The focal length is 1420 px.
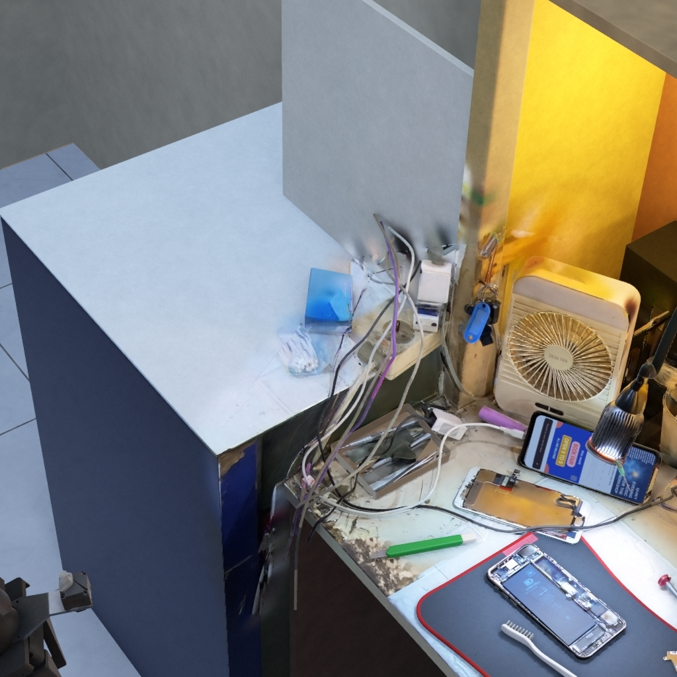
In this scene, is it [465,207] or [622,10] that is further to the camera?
[465,207]

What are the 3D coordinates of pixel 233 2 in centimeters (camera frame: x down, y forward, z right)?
(-60.7, 255.7, -19.0)

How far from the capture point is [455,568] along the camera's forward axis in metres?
1.653

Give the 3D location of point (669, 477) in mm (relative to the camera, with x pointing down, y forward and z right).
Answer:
(173, 1765, 412)

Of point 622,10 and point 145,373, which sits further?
point 145,373

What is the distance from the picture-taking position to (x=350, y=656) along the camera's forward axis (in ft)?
6.889

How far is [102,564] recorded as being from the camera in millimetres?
2290

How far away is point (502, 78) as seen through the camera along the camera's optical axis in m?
1.514

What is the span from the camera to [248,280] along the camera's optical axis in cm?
188.8

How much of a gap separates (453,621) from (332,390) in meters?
0.319

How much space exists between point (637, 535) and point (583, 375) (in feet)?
0.685

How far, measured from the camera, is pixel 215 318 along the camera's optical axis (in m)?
1.830

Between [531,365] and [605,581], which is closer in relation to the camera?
[605,581]

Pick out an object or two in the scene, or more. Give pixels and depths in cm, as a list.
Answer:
- opened phone (573,610): 160.1 cm
- green cutter knife (422,547): 166.3 cm
- blue box (329,289): 184.4 cm
- detached phone screen (479,489): 173.7 cm

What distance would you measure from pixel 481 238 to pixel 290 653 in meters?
0.712

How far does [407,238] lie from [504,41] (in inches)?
14.69

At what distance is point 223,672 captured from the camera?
1.978 meters

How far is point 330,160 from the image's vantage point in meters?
1.876
